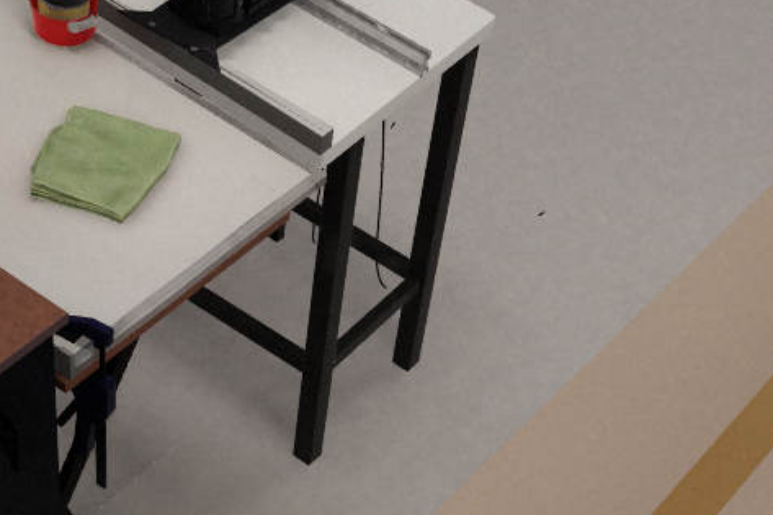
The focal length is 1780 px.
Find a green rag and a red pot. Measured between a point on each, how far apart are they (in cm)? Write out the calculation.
Green rag: at (85, 169), depth ≈ 217.6 cm
Red pot: at (41, 22), depth ≈ 230.0 cm
Gap in the image plane ≈ 22.8 cm
Depth gap = 230.0 − 217.6 = 12.4 cm
Total distance = √(gap in the image plane² + depth gap²) = √(22.8² + 12.4²) = 26.0 cm
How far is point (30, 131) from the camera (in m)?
2.219
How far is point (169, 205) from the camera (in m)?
2.176
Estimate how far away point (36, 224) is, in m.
2.121
